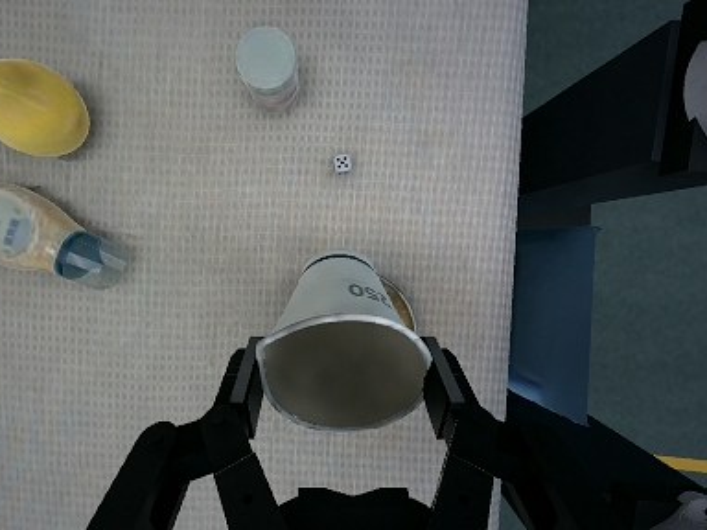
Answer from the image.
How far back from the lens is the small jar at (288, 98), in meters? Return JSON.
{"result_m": 0.286}
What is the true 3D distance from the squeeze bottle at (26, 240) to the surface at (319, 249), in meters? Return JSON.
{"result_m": 0.267}
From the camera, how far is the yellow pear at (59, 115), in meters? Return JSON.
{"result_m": 0.241}
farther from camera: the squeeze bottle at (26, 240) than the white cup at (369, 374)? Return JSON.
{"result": true}
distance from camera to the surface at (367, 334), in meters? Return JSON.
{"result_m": 0.194}
